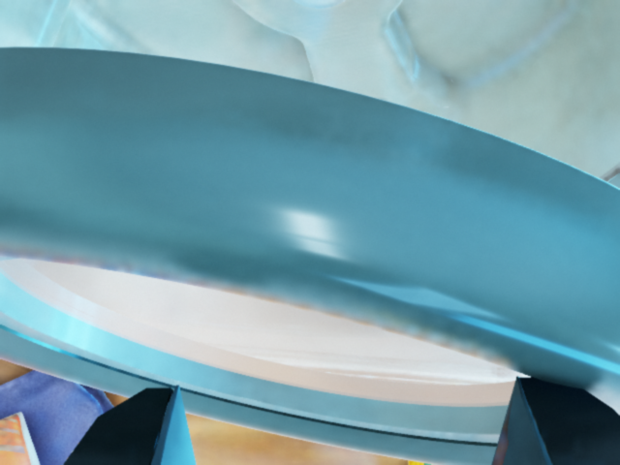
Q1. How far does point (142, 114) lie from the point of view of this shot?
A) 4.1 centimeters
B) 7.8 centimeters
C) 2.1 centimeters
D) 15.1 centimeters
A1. B) 7.8 centimeters

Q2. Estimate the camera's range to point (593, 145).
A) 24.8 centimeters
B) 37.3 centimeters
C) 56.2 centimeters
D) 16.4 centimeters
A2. A) 24.8 centimeters

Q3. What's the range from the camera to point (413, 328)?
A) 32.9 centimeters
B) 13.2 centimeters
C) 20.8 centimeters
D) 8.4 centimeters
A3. D) 8.4 centimeters

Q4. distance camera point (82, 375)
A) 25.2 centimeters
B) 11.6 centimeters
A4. A) 25.2 centimeters

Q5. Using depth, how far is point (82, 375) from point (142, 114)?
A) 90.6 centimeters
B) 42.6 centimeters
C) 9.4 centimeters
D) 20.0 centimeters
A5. D) 20.0 centimeters

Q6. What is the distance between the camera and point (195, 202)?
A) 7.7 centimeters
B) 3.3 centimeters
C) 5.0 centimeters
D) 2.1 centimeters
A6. A) 7.7 centimeters

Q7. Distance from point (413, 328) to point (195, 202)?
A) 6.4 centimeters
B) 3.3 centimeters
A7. B) 3.3 centimeters

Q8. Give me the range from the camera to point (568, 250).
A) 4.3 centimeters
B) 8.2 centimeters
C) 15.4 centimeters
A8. B) 8.2 centimeters

